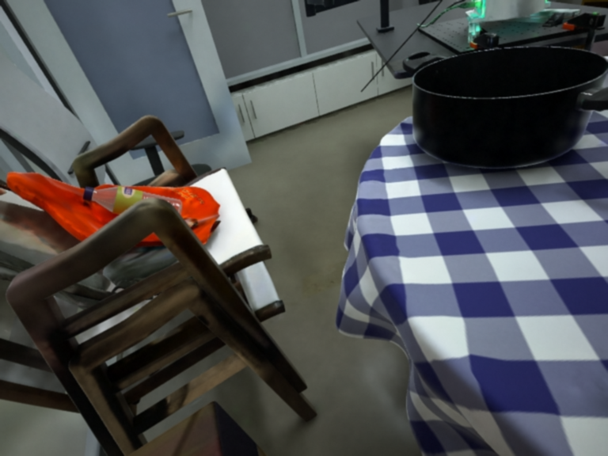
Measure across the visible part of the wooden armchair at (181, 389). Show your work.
Physical size ≈ 33.9 cm
Endpoints: (111, 435), (253, 344)
Size in pixels = sqrt((253 - 111)^2 + (435 - 344)^2) = 169 px
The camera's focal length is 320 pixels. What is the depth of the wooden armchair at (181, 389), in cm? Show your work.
Distance from the camera = focal length * physical size / size in pixels = 320 * 33.9 / 169 = 64.2 cm
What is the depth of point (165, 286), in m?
0.527
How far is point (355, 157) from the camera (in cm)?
216.3
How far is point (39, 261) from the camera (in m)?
0.584
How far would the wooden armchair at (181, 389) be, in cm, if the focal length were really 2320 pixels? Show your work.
Distance from the camera = focal length * physical size / size in pixels = 2320 * 33.9 / 169 = 465.4 cm
